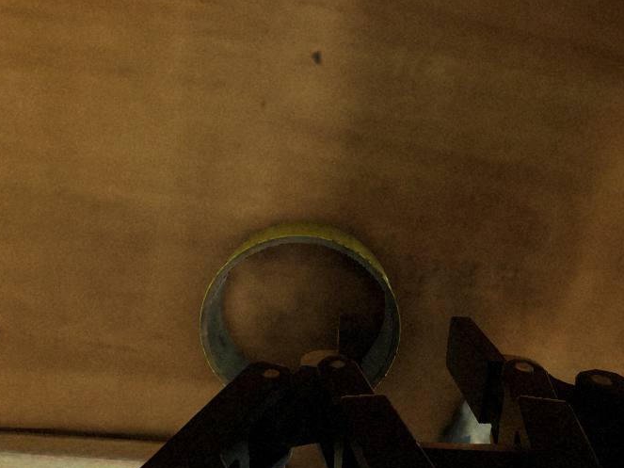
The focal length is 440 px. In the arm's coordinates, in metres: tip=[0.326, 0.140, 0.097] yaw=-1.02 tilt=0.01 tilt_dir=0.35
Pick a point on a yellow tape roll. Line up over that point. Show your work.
Yellow tape roll: pixel (323, 235)
Spot straight below the gripper: (398, 324)
Gap right in the picture ≈ -0.032 m
Gap up in the picture ≈ 0.036 m
Picture right, in the arm's axes = (cos(yaw), sin(yaw)) = (cos(-1.02), sin(-1.02)) = (0.523, -0.852)
Picture up, in the arm's axes = (-sin(yaw), cos(yaw)) = (0.852, 0.523)
Move = gap right × picture right + gap up × picture up = -0.032 × (0.523, -0.852) + 0.036 × (0.852, 0.523) = (0.014, 0.046) m
Target = tip + move = (0.326, 0.140) + (0.014, 0.046) = (0.340, 0.186) m
Distance to move = √(0.014² + 0.046²) = 0.048 m
Lined up to begin with (within 0.02 m)? 0.048 ≥ 0.02, so no
